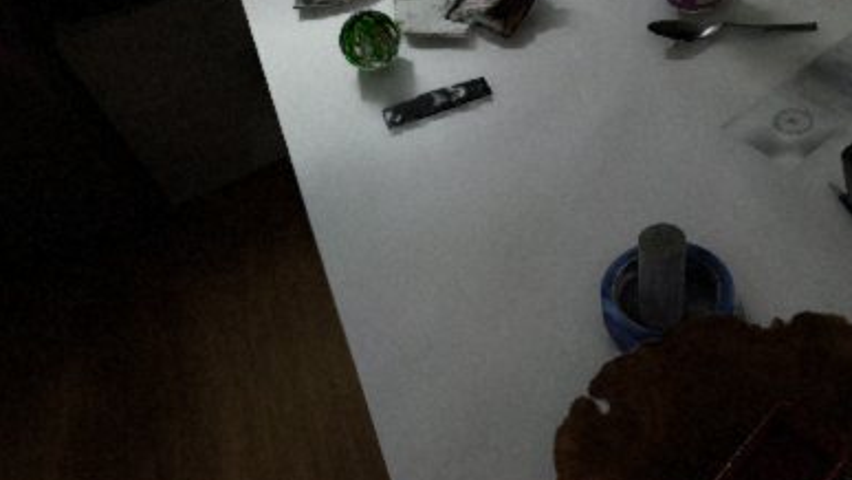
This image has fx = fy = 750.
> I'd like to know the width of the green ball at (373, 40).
About 6.0 cm
